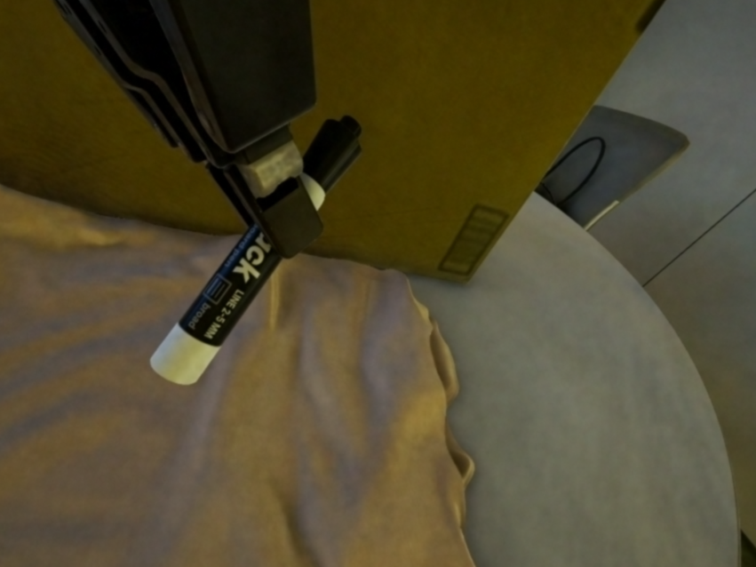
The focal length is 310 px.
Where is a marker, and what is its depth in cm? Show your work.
Location: (212, 316)
Edges: (166, 379), (268, 243)
Apparent size = sqrt((268 - 166)^2 + (379 - 243)^2) = 170 px
Actual size ≈ 6.1 cm
Depth = focal length * actual size / apparent size = 310 * 6.1 / 170 = 11.1 cm
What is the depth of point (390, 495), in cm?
14.5
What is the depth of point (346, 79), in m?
0.21
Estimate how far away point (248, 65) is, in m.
0.06
